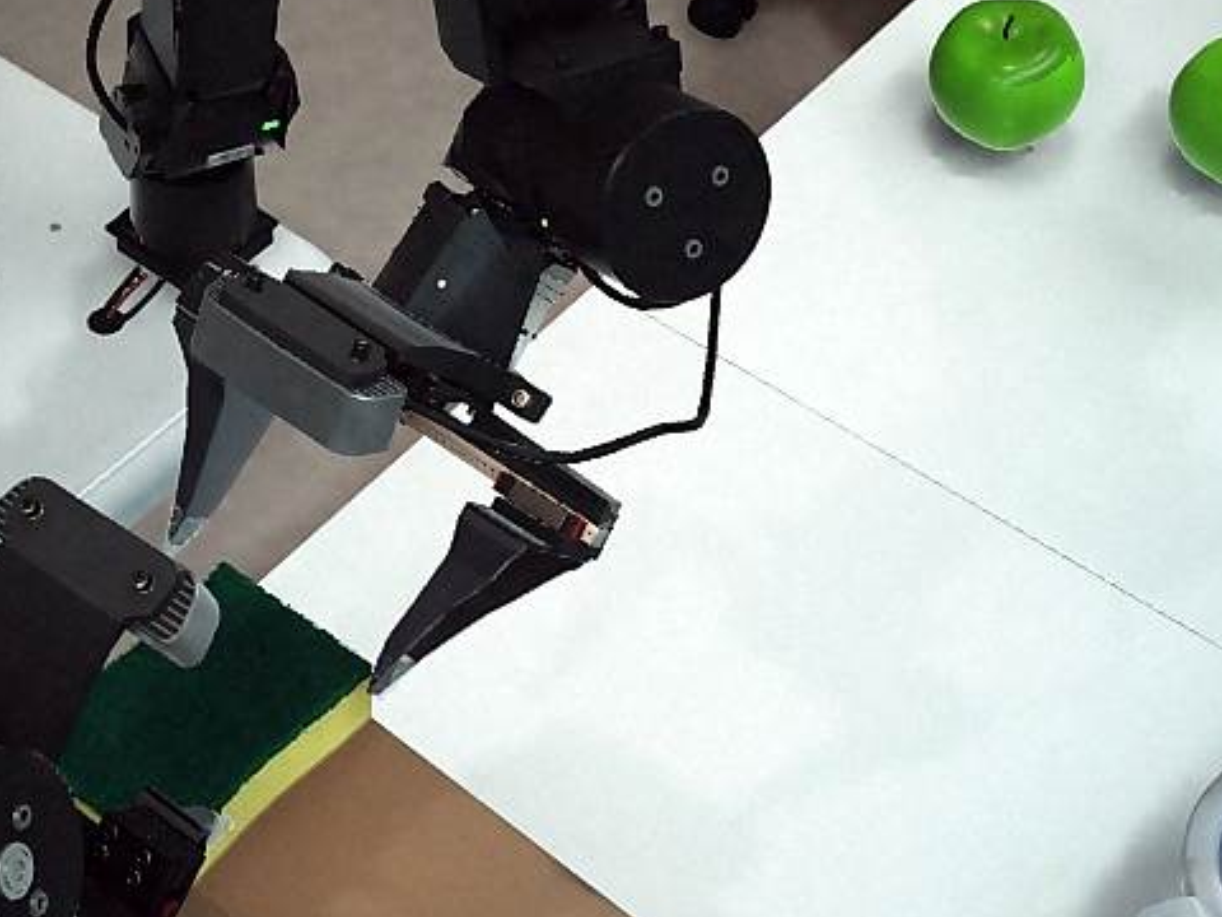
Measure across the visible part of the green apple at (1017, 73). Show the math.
True span ~ 7.8 cm
Edge pixels: (929, 73), (1083, 73)
Span in pixels = 1083 - 929 = 154 px
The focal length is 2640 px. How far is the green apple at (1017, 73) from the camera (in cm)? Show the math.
Depth = focal length * true span / span in pixels = 2640 * 7.8 / 154 = 133.7 cm
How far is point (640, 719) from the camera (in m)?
1.147
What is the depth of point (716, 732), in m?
1.144
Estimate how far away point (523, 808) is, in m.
1.115
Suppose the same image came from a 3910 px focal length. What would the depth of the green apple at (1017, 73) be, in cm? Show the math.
Depth = focal length * true span / span in pixels = 3910 * 7.8 / 154 = 198.0 cm
